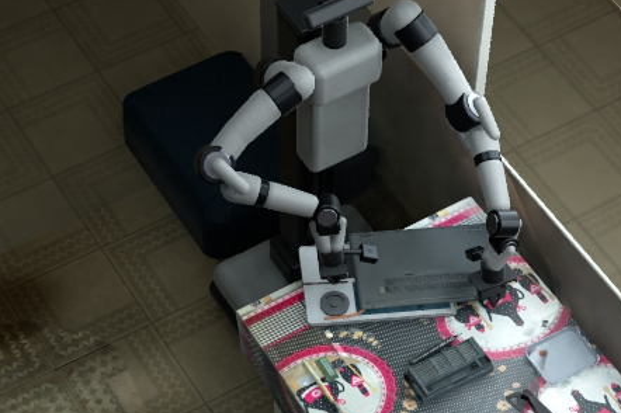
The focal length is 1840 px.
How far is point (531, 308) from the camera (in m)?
4.465
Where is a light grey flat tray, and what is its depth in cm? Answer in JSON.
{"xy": [558, 350], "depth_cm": 438.9}
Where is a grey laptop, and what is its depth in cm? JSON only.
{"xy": [333, 302], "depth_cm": 444.9}
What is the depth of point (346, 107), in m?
4.469
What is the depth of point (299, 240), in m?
5.037
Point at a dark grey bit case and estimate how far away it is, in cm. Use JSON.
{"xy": [412, 387], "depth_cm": 432.4}
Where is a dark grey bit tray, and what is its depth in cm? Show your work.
Location: (450, 370)
Opposite edges: (415, 384), (483, 350)
Size in the image = √((483 − 415)² + (384 − 350)²) = 76 px
Real size ≈ 18.5 cm
Depth = focal length × real size ÷ size in the image = 1840 × 18.5 ÷ 76 = 447.9 cm
